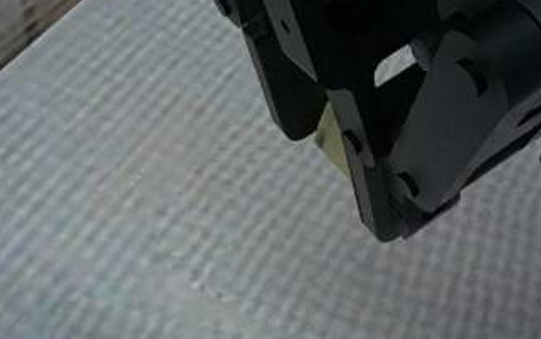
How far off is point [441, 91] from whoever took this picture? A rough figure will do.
About 12 cm.
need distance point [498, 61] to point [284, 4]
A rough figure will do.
About 5 cm.
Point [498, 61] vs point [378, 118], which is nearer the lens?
Point [498, 61].
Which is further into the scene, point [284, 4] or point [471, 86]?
Point [284, 4].
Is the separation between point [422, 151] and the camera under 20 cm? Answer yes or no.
Yes.
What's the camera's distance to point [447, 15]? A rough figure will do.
About 12 cm.
